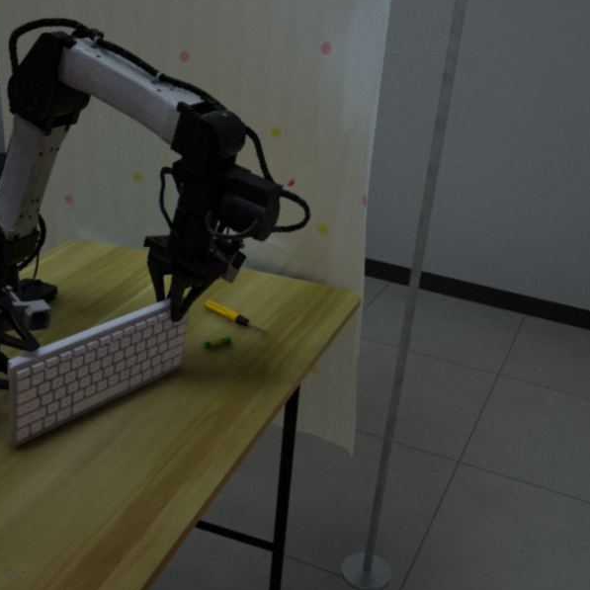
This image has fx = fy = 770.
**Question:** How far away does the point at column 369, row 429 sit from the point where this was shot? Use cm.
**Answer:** approximately 235.5cm

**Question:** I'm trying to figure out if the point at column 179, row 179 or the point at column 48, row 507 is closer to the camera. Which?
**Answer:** the point at column 48, row 507

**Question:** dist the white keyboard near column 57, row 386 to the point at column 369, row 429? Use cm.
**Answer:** approximately 153.8cm

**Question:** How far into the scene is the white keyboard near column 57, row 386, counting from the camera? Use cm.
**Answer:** approximately 93.9cm

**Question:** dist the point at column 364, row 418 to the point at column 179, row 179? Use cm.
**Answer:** approximately 154.5cm

